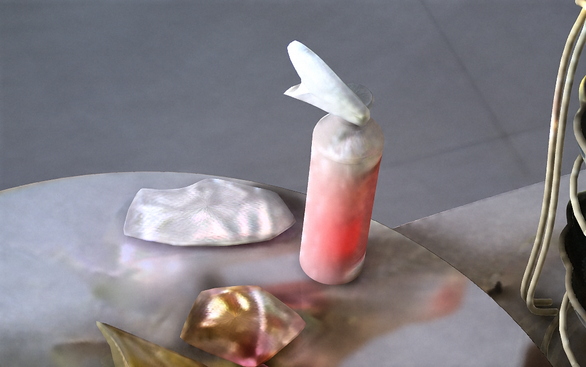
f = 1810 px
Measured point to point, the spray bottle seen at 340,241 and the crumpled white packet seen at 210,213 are 0.4 ft apart.
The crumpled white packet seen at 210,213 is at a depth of 4.8 ft.
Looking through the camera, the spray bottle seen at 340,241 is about 4.6 ft away.
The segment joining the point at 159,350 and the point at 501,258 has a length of 1.1 ft.
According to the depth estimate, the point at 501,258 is 5.0 ft from the camera.
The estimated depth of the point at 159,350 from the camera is 4.5 ft.
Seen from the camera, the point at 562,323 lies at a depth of 4.7 ft.
